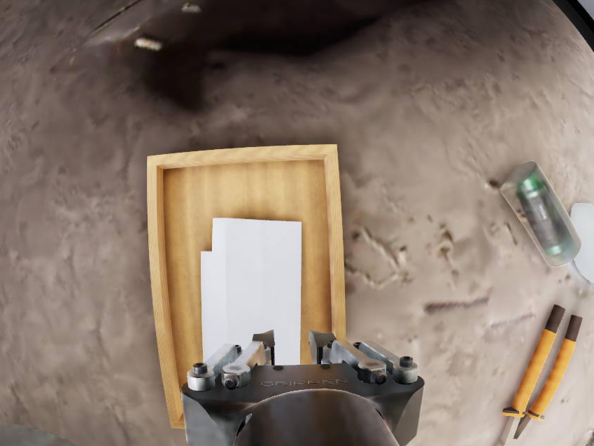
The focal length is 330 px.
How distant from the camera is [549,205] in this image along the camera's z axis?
0.812 feet

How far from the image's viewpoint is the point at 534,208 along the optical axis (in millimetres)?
254

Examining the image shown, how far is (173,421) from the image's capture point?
9.18 inches

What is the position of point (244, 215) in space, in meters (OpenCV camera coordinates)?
(-0.042, -0.006, 0.263)

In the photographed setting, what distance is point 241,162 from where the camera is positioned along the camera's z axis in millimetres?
262

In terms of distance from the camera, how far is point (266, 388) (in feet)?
0.36

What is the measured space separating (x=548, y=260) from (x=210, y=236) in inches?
12.93

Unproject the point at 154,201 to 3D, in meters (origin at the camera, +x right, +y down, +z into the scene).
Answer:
(-0.110, -0.018, 0.242)

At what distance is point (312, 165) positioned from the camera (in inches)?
10.57

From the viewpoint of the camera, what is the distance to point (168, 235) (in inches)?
10.15

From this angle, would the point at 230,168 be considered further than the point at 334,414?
Yes

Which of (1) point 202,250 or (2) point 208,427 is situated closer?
(2) point 208,427

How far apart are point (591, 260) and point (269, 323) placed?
372 millimetres

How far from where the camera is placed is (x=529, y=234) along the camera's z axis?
281 millimetres

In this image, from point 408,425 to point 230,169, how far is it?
0.727 ft

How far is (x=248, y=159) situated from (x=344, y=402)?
0.21 metres

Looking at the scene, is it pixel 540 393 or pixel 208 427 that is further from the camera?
pixel 540 393
